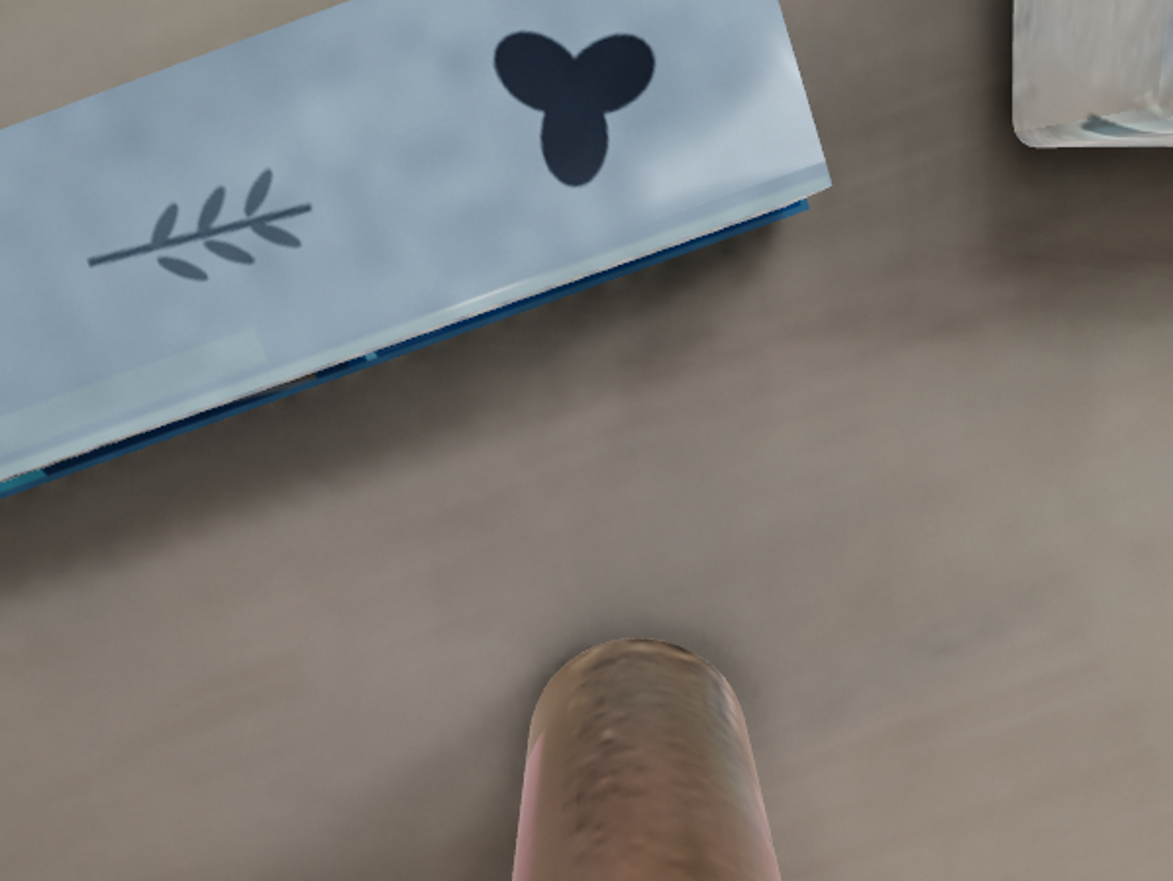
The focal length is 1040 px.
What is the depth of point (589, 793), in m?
0.183
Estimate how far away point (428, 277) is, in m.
0.146
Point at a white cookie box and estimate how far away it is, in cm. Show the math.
Position in the image: (503, 106)
Endpoints: (145, 76), (256, 392)
Span in pixels = sqrt((256 - 145)^2 + (392 - 76)^2) = 335 px
Real span: about 4.4 cm
Distance from the camera = focal length * real span / span in pixels = 1040 * 4.4 / 335 = 13.7 cm
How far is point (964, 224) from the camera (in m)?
0.234
